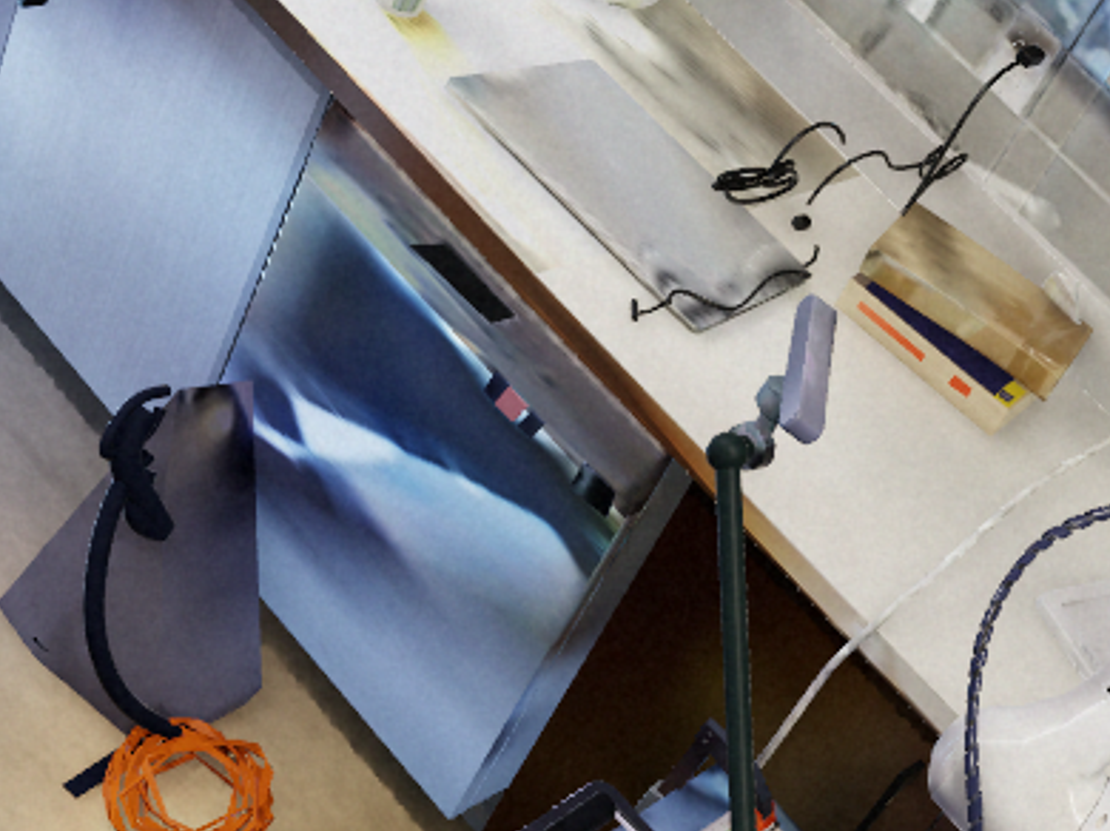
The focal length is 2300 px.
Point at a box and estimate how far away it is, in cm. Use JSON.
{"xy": [980, 397], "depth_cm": 269.1}
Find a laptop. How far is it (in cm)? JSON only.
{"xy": [584, 143], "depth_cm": 271.3}
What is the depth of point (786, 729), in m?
2.461
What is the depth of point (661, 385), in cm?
249.7
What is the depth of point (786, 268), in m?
2.725
